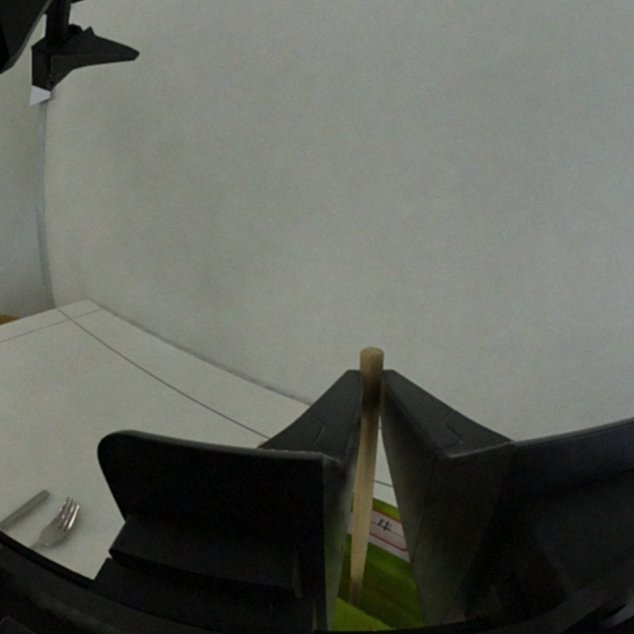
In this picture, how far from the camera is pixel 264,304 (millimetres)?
The camera is 493 mm from pixel 264,304.
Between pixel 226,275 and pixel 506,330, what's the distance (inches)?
Roughly 14.7 in in a straight line.
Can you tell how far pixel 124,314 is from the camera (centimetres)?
It's 69.7 cm away.
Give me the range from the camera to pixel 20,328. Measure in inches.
22.8 in, roughly.
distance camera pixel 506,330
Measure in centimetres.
The depth is 34.8 cm.
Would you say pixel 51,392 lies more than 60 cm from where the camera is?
no
